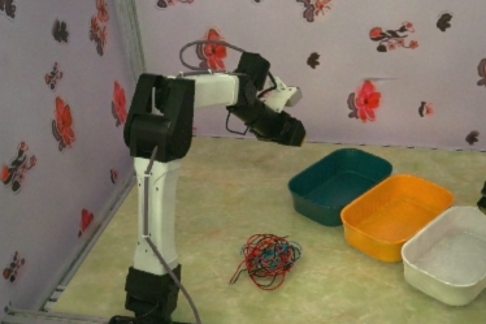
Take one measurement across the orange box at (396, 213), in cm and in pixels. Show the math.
True size ≈ 14.1 cm
Edges: (370, 189), (417, 233)
Apparent size = √((417 - 370)² + (233 - 189)²) = 64 px
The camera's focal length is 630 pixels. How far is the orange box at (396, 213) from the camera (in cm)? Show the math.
Distance = focal length × true size / apparent size = 630 × 14.1 / 64 = 138.8 cm
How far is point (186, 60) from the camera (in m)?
1.687
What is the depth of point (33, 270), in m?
1.309
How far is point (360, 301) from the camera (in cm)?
121.0
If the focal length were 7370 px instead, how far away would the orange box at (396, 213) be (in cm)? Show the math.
Distance = focal length × true size / apparent size = 7370 × 14.1 / 64 = 1623.7 cm
